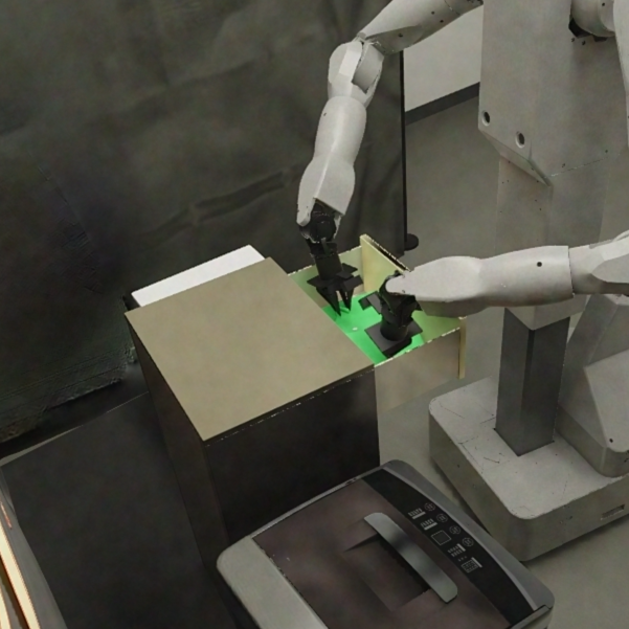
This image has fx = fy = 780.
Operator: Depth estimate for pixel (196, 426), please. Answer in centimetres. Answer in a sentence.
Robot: In this image, the depth of pixel (196, 426) is roughly 139 cm.
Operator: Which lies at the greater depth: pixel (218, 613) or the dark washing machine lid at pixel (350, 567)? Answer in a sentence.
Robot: Of pixel (218, 613) and the dark washing machine lid at pixel (350, 567), the more remote from the camera is pixel (218, 613).
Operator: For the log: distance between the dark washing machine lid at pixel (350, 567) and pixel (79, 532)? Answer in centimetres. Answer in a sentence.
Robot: Taking depth into account, the dark washing machine lid at pixel (350, 567) and pixel (79, 532) are 127 cm apart.
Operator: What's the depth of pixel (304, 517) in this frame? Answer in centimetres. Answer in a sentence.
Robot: From the viewpoint of this photo, pixel (304, 517) is 150 cm away.
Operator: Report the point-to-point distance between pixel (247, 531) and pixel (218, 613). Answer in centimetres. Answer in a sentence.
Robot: The distance of pixel (247, 531) from pixel (218, 613) is about 70 cm.
